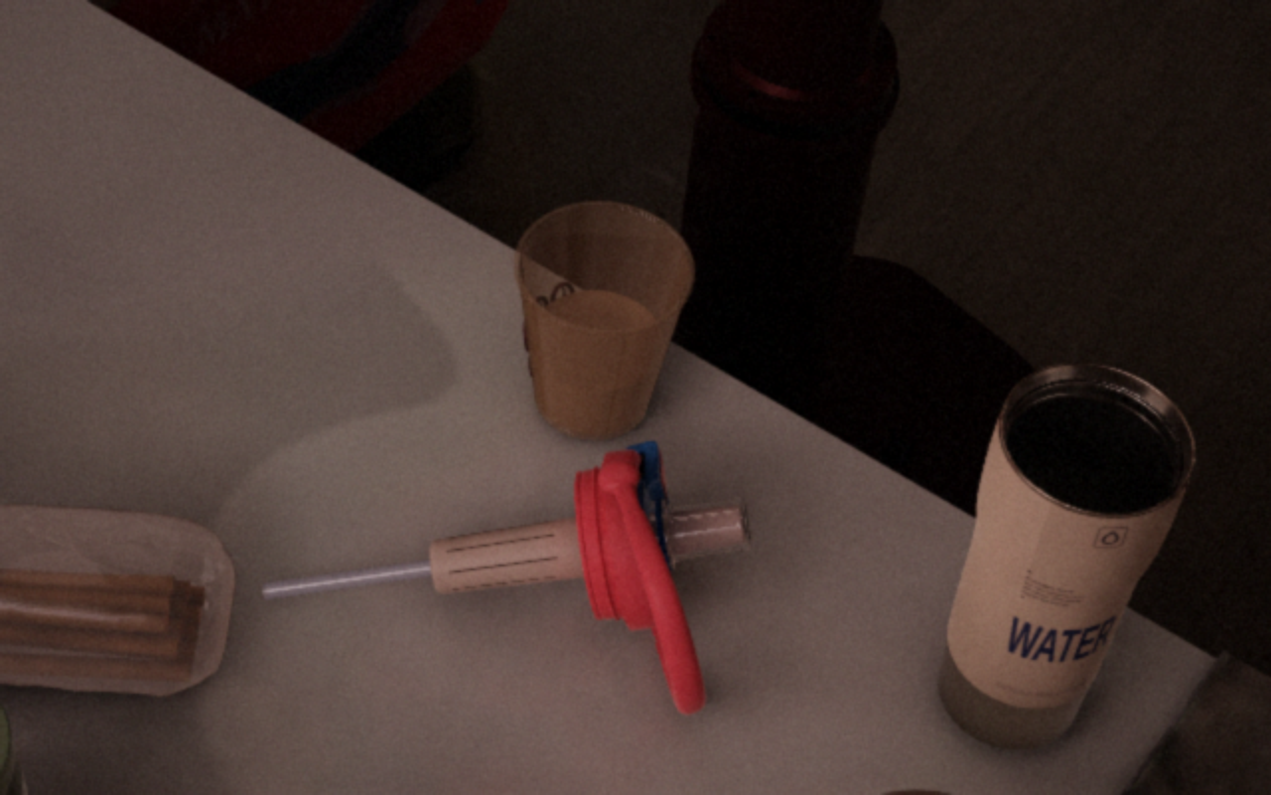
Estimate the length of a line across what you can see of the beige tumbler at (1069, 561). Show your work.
Real span ~ 7.4 cm
Opposite edges: (975, 530), (1135, 583)
Span in the image = sqrt((1135 - 975)**2 + (583 - 530)**2) = 169 px
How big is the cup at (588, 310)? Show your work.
Real span ~ 12.3 cm
Opposite edges: (547, 421), (628, 205)
Span in the image = sqrt((628 - 547)**2 + (421 - 205)**2) = 231 px
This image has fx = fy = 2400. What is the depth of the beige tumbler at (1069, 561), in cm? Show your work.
Depth = focal length * real span / span in the image = 2400 * 7.4 / 169 = 105.1 cm
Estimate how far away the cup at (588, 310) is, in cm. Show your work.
Depth = focal length * real span / span in the image = 2400 * 12.3 / 231 = 127.8 cm
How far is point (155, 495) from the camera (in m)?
1.232
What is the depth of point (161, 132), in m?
1.401
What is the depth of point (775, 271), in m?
1.728
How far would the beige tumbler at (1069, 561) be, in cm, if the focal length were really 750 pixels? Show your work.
Depth = focal length * real span / span in the image = 750 * 7.4 / 169 = 32.8 cm
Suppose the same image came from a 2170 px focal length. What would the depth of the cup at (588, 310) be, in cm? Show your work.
Depth = focal length * real span / span in the image = 2170 * 12.3 / 231 = 115.5 cm
